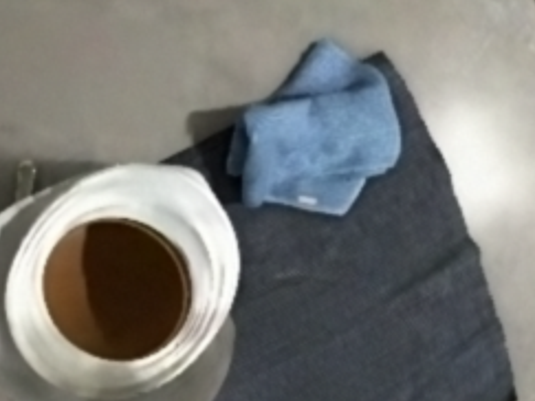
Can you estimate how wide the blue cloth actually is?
11.3 cm

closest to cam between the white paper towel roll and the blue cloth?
the white paper towel roll

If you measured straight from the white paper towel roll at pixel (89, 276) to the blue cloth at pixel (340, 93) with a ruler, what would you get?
26.5 cm

